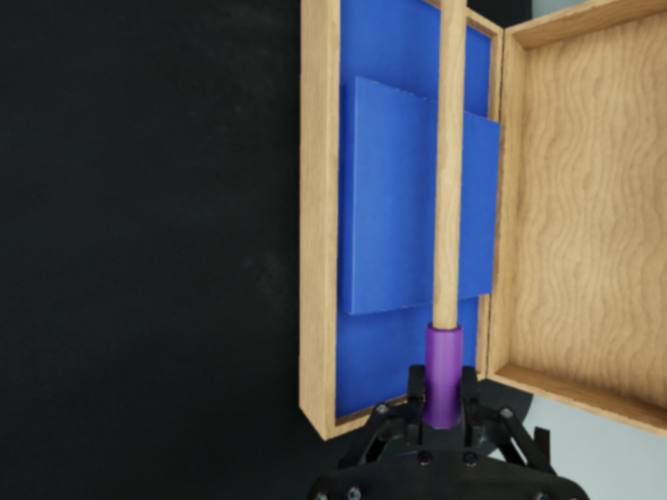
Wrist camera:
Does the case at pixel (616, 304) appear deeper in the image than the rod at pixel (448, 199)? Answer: yes
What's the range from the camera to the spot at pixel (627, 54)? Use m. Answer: 0.168
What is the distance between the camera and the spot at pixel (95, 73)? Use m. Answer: 0.178
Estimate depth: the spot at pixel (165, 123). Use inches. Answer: 7.4
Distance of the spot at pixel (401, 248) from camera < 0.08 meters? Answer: no
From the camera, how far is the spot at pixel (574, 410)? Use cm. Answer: 29.9
